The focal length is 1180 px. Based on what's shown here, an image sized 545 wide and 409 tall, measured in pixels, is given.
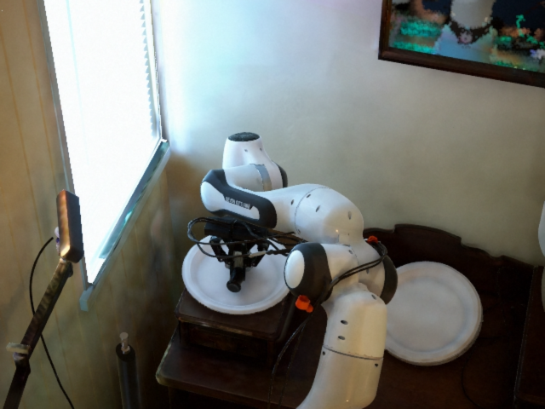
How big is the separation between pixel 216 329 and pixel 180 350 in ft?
0.39

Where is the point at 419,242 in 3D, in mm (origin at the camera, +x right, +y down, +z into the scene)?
(347, 90, 2788)

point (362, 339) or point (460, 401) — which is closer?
point (362, 339)

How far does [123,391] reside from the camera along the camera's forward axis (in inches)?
68.33

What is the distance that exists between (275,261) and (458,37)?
695 millimetres

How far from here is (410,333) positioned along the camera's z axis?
106.96 inches

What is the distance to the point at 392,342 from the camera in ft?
8.84

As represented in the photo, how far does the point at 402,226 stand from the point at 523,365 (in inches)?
17.50

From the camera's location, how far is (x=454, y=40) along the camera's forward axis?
7.854ft

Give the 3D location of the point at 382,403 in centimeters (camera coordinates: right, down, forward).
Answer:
(24.4, 44.0, 261.3)

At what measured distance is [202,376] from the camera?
2661 millimetres

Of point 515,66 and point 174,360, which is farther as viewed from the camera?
point 174,360

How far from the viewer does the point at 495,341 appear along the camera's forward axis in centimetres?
264.2

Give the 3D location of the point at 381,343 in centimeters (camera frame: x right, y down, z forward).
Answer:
(19.0, 24.2, 205.4)

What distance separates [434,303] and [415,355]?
0.15 metres

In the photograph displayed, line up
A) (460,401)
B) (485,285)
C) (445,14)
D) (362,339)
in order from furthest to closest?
(485,285) > (460,401) > (445,14) > (362,339)

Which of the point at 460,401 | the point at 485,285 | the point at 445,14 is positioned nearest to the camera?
the point at 445,14

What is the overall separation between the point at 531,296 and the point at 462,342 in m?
0.19

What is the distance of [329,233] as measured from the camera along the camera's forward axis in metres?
2.15

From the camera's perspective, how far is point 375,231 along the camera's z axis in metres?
2.80

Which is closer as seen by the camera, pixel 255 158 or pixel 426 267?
pixel 255 158

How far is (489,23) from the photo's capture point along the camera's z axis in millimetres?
2341

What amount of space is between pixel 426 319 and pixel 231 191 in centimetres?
65.1
